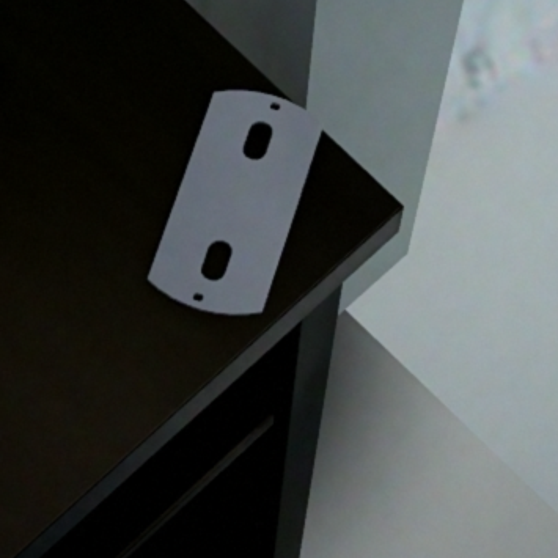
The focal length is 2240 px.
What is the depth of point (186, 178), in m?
0.819
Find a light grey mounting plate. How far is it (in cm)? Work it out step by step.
Location: (206, 209)
Opposite edges: (181, 184), (292, 221)
Size in the image = √((292 − 181)² + (221 − 184)²) = 117 px
True size ≈ 4.3 cm
Distance from the camera = focal length × true size ÷ size in the image = 2240 × 4.3 ÷ 117 = 82.3 cm
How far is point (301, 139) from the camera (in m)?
0.831
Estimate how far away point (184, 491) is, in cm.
103.3
